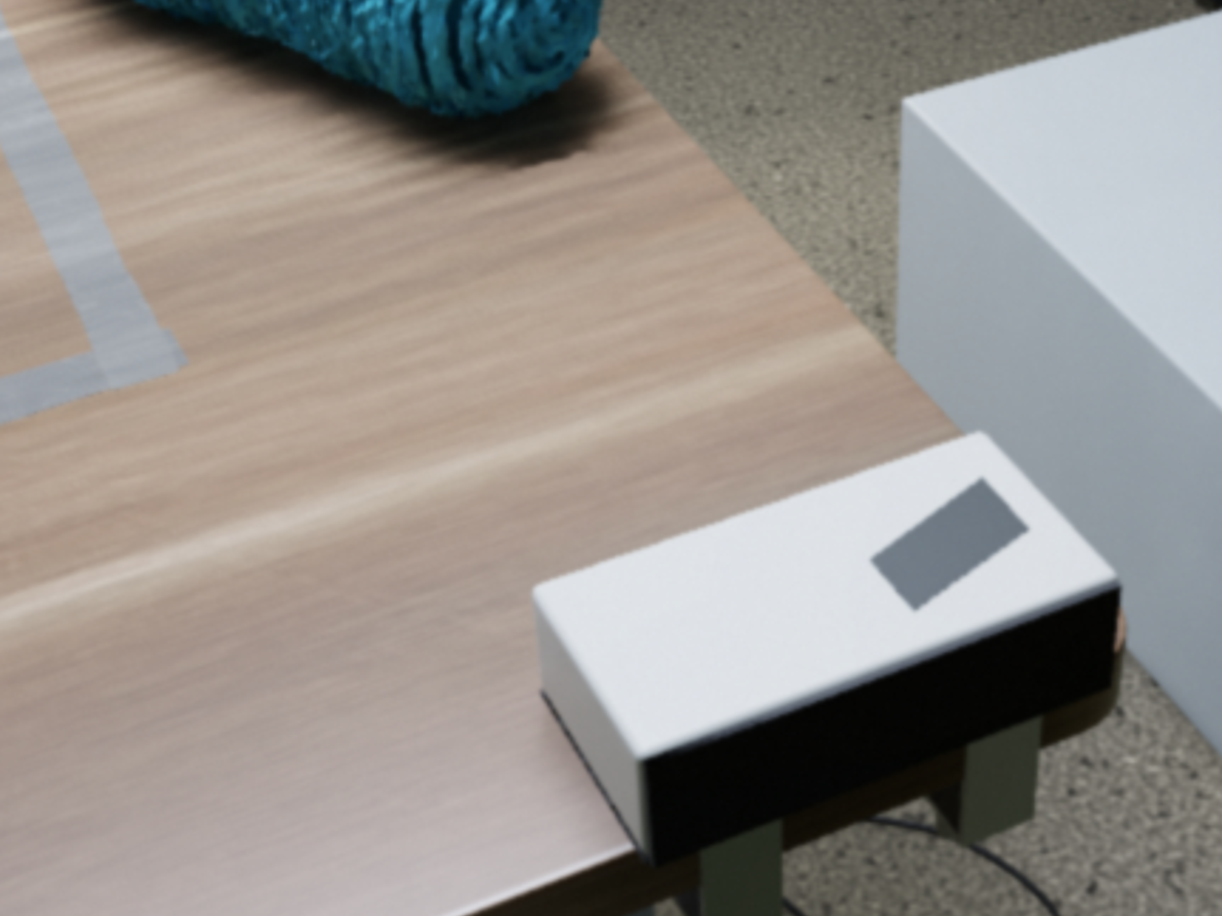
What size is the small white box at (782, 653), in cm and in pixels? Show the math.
Physical size: about 14.9 cm
Edge pixels: (567, 738), (1082, 536)
Size in the image = sqrt((1082 - 567)^2 + (738 - 536)^2) = 553 px
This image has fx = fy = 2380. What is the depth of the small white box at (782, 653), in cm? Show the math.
Depth = focal length * physical size / size in the image = 2380 * 14.9 / 553 = 64.1 cm
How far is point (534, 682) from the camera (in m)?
0.667
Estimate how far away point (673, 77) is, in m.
2.578
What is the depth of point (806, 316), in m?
0.796
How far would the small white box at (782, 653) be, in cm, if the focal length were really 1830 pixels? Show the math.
Depth = focal length * physical size / size in the image = 1830 * 14.9 / 553 = 49.3 cm
